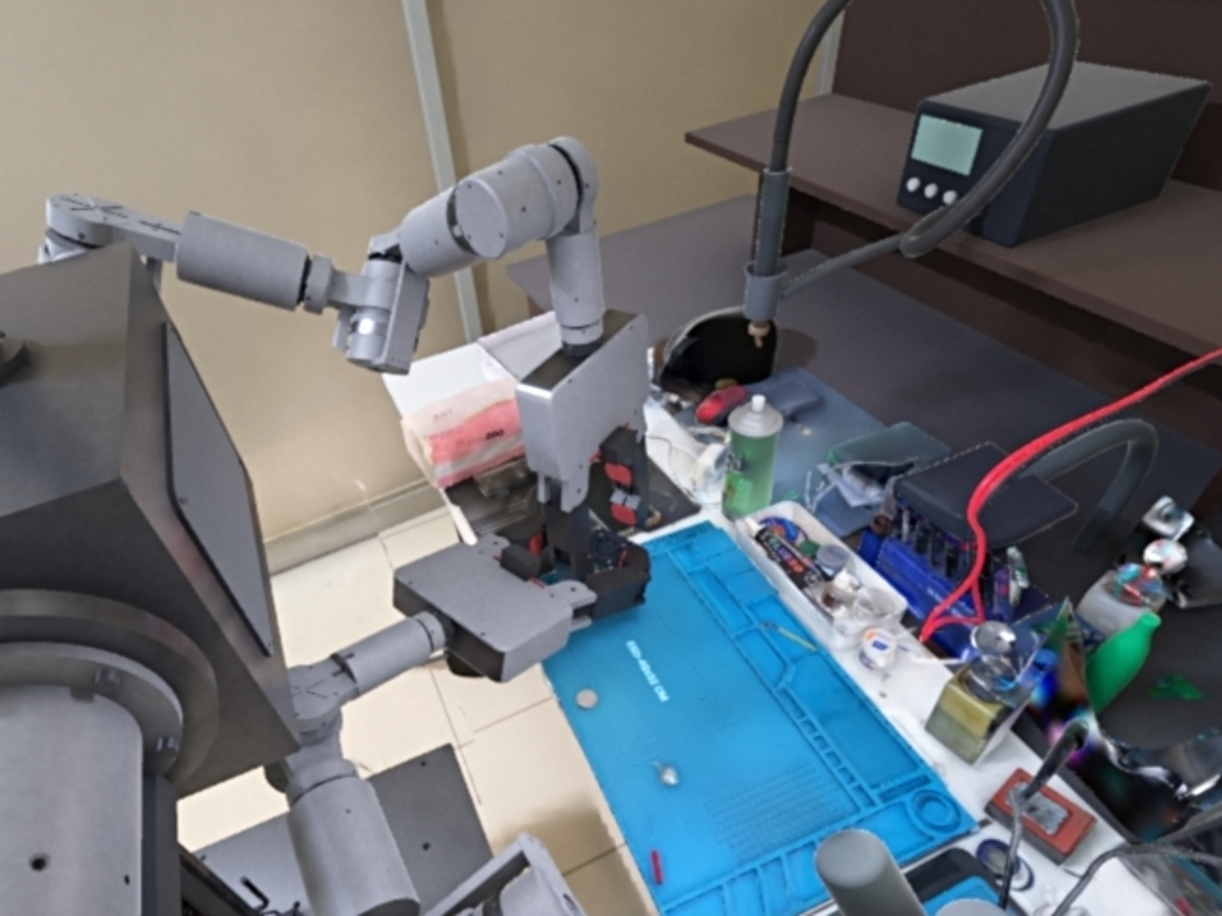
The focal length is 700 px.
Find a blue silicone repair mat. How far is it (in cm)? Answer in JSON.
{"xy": [727, 691], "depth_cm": 80.8}
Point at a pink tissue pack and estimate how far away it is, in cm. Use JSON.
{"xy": [481, 428], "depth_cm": 111.2}
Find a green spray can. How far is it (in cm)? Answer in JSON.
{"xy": [740, 475], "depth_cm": 94.0}
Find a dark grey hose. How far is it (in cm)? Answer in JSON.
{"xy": [813, 34], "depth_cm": 71.8}
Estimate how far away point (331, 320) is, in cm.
186.7
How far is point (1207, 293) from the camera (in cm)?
72.8
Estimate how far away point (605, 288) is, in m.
1.580
